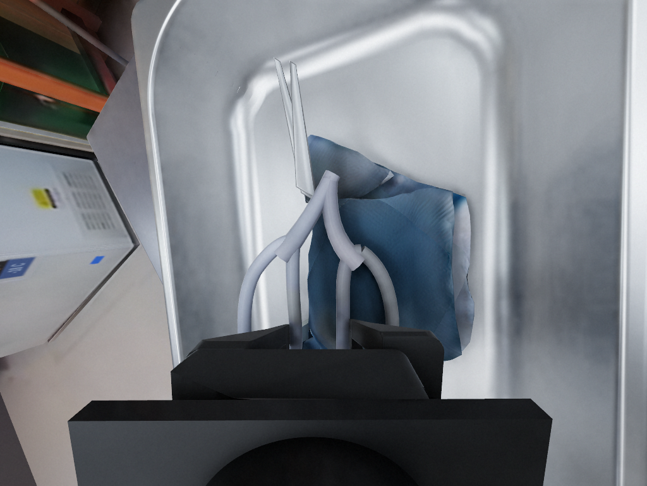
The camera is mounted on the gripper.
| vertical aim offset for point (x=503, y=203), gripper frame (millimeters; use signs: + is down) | -79 |
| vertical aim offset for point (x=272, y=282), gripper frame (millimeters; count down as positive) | -6 |
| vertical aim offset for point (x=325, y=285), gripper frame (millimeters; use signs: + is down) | -22 |
